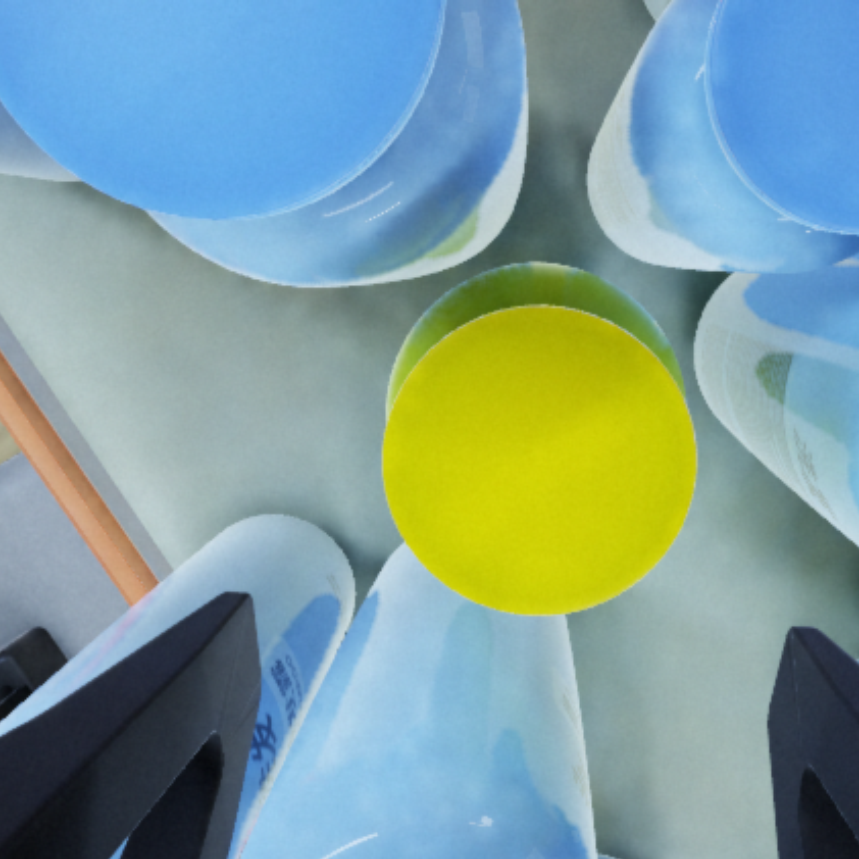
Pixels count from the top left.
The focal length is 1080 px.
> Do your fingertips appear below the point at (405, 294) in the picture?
Yes.
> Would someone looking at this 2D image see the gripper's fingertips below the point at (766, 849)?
No.
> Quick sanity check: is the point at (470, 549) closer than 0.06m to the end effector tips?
Yes.
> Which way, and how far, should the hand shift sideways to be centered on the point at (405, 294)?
Left 4cm.
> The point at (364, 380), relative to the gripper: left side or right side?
Left.
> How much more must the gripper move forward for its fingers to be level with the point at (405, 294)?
21cm.
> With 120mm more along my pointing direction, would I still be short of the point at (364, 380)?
Yes.
